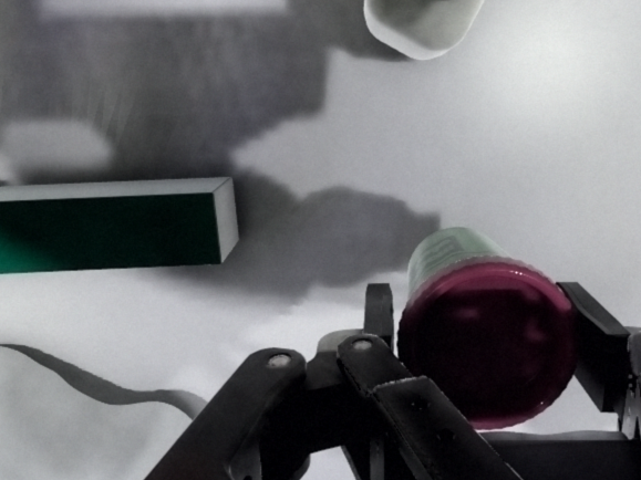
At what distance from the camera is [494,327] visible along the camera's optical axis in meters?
0.143

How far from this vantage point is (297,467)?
11.8cm

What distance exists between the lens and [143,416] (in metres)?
0.277

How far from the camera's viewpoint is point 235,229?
0.259 m

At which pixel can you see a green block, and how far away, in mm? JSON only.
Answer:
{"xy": [61, 216], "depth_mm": 234}

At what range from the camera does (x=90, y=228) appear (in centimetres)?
23.5

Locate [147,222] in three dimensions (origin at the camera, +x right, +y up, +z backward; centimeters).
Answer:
(-7.1, 1.0, -23.2)

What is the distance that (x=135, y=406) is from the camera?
283mm

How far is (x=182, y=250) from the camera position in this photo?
0.769ft

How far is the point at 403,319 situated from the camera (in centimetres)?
13.9
